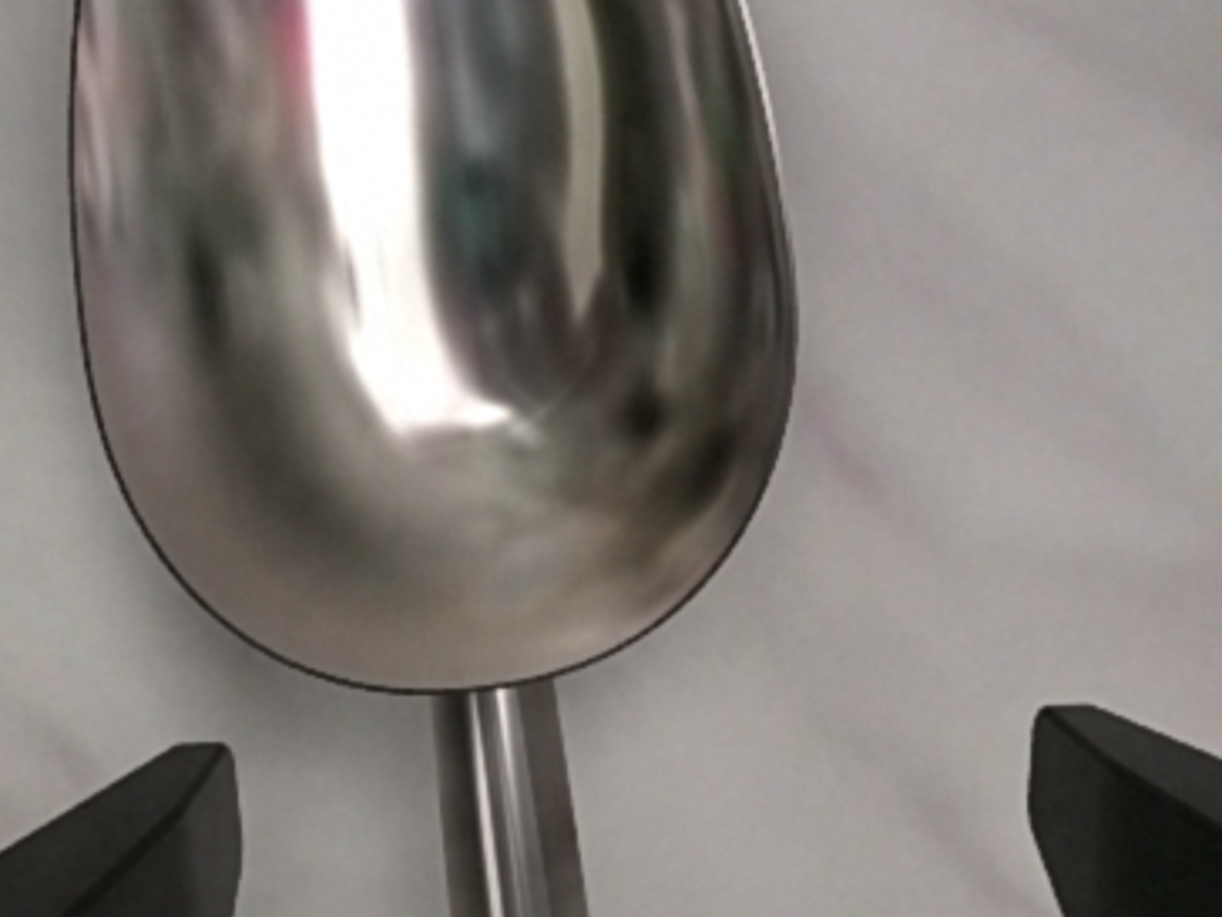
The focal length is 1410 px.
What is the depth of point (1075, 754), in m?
0.100
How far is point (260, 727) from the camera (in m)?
0.237
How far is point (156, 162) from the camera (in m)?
0.215
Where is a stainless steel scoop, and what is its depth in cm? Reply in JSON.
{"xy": [330, 206], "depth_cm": 23.4}
